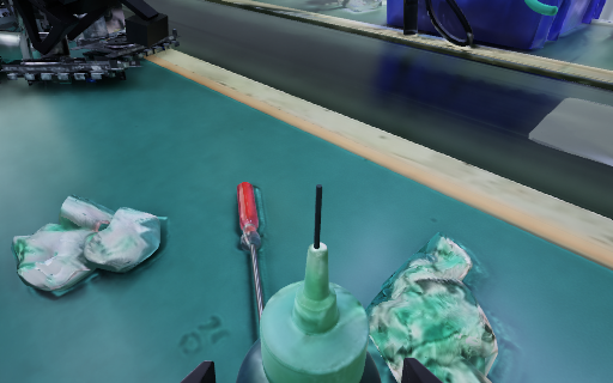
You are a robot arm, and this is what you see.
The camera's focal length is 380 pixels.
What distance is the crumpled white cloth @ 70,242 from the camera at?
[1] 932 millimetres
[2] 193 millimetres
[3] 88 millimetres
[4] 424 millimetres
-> 2
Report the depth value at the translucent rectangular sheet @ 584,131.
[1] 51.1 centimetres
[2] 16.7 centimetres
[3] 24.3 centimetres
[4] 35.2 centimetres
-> 4
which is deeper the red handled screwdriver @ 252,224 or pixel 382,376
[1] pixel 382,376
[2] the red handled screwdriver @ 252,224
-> 2
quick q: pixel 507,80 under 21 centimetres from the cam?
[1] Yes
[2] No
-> 2
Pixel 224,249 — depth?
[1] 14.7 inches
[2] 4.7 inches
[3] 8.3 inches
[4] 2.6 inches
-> 3
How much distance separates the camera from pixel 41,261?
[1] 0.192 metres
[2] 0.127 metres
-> 1
